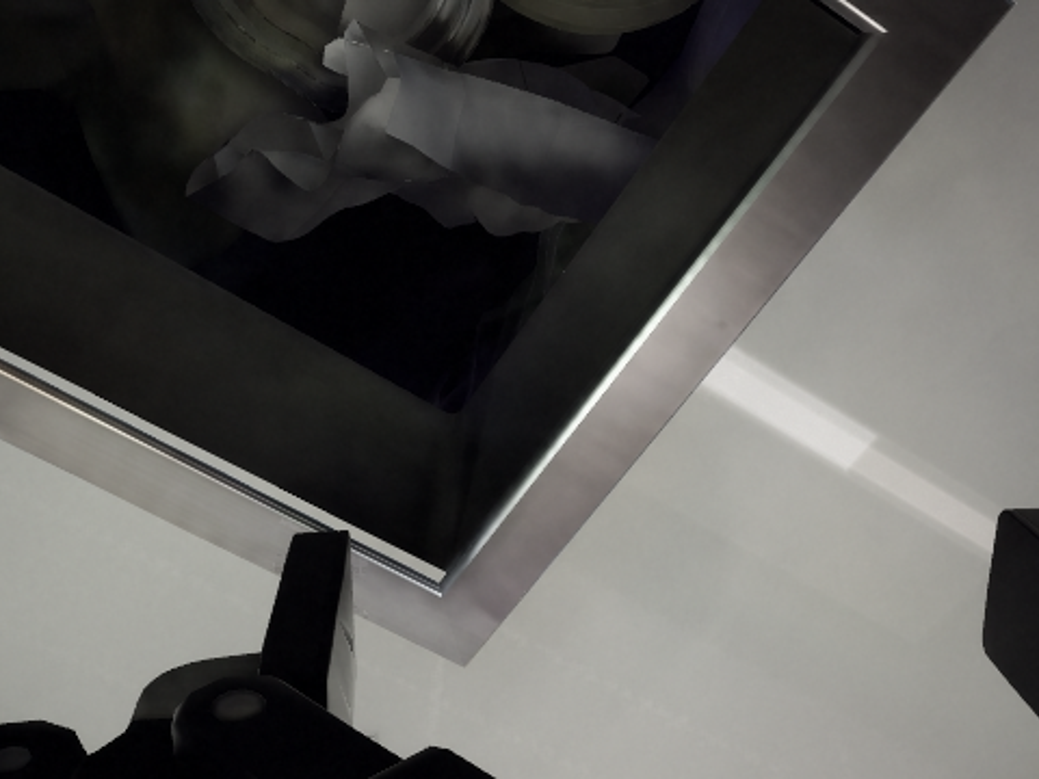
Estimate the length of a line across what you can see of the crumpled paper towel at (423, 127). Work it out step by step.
Real size ≈ 13.6 cm
Endpoints: (238, 133), (620, 122)
Size in pixels = sqrt((620 - 238)^2 + (133 - 122)^2) = 382 px
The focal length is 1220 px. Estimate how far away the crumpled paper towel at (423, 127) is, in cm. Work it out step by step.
Depth = focal length * real size / size in pixels = 1220 * 13.6 / 382 = 43.4 cm
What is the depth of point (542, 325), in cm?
32.1
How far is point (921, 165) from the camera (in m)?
0.234
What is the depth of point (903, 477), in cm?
26.9
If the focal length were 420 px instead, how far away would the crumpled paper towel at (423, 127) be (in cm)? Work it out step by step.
Depth = focal length * real size / size in pixels = 420 * 13.6 / 382 = 15.0 cm
